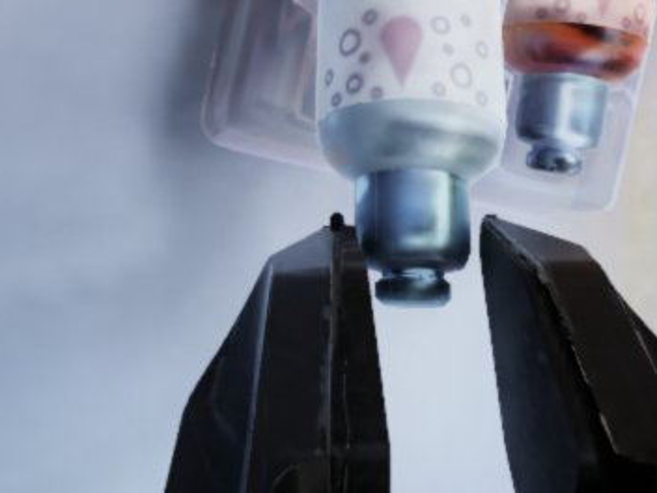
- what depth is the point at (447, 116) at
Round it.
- 0.10m
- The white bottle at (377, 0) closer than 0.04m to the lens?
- no
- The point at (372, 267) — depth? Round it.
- 0.10m
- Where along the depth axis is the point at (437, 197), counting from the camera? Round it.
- 0.10m
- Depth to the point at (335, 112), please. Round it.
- 0.10m
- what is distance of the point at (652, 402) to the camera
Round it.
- 0.06m
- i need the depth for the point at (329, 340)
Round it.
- 0.07m
